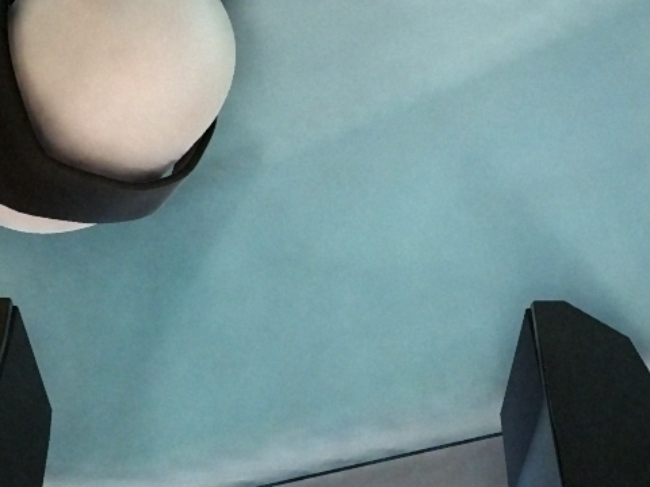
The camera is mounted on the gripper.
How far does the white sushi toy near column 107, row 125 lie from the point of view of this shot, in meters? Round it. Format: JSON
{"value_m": 0.12}
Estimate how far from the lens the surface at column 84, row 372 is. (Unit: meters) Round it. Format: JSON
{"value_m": 0.17}
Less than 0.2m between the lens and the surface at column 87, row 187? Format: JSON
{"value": true}
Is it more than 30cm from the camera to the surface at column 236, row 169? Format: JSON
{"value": false}
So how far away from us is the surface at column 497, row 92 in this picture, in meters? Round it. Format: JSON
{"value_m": 0.15}
